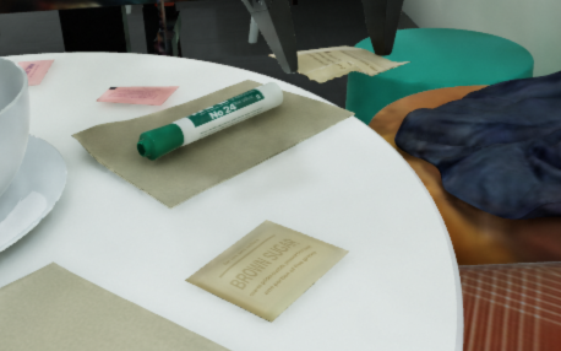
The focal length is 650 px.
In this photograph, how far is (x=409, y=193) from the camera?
374mm

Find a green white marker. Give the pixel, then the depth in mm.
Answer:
[267,98], 459 mm

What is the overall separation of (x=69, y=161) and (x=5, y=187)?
7.8cm

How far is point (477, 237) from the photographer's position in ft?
2.91

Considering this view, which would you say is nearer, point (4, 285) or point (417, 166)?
point (4, 285)

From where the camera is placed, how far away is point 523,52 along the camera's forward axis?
58.57 inches

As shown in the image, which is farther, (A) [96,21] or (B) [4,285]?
(A) [96,21]

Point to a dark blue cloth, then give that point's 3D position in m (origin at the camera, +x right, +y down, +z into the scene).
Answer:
[529, 125], at (0.349, -0.073, 0.968)

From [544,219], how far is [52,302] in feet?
2.31

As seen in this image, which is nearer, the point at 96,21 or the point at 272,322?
the point at 272,322

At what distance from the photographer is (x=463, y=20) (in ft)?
7.02

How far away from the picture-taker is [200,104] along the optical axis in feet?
1.58

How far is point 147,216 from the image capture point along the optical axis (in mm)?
356

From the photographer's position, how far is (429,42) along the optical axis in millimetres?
1554

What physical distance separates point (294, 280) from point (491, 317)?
17.86 inches

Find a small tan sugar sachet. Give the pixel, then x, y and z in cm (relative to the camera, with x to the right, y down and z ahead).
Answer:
(341, 64), at (2.8, -5.3, 31.1)

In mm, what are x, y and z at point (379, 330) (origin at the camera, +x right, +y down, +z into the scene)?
(39, 63, 280)

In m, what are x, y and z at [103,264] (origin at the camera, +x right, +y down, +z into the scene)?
(-0.089, 0.044, 0.319)

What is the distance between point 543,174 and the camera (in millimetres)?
875

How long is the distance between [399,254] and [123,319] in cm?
13.5
